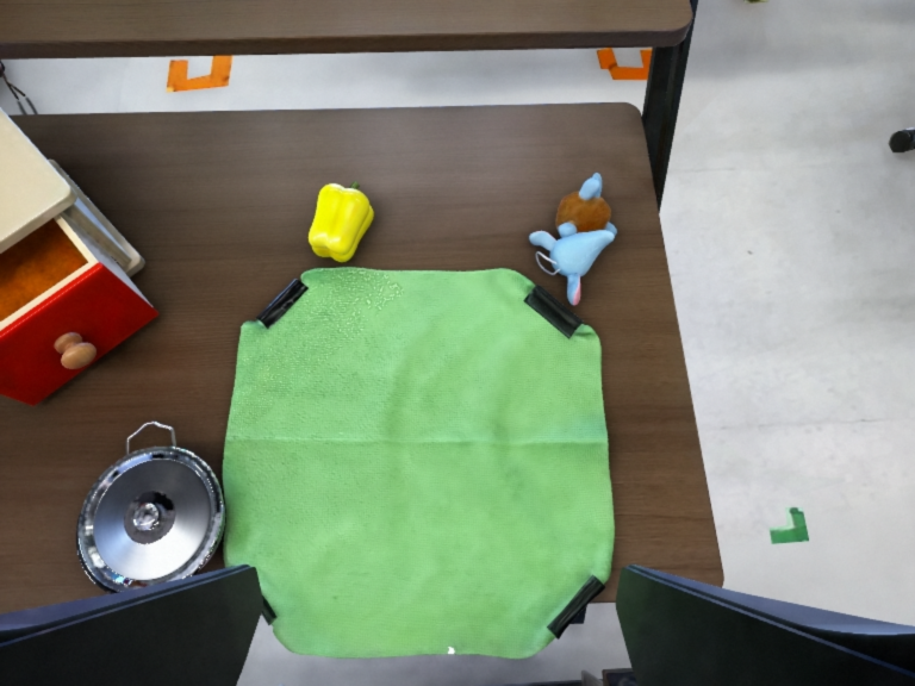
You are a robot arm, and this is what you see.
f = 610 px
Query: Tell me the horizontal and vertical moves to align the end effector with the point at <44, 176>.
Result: The offset is 285 millimetres to the left and 6 millimetres up.
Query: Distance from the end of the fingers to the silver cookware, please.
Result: I estimate 357 millimetres.
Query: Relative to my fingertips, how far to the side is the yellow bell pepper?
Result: Just about 92 millimetres to the left.
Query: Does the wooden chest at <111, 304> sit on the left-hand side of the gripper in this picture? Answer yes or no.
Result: yes
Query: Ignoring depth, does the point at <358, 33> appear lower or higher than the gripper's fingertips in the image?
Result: The point at <358, 33> is higher in the image.
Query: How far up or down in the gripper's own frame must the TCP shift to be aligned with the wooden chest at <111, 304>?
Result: In the tool frame, the vertical correction needed to align with the wooden chest at <111, 304> is 83 millimetres down.
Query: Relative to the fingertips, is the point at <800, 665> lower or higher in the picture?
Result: The point at <800, 665> is lower in the picture.
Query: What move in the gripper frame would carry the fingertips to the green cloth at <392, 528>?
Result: Using the gripper's own axes, the move from the fingertips to the green cloth at <392, 528> is 44 millimetres to the left, 226 millimetres down and 243 millimetres forward.
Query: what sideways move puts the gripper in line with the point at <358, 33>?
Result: Just about 70 millimetres to the left.
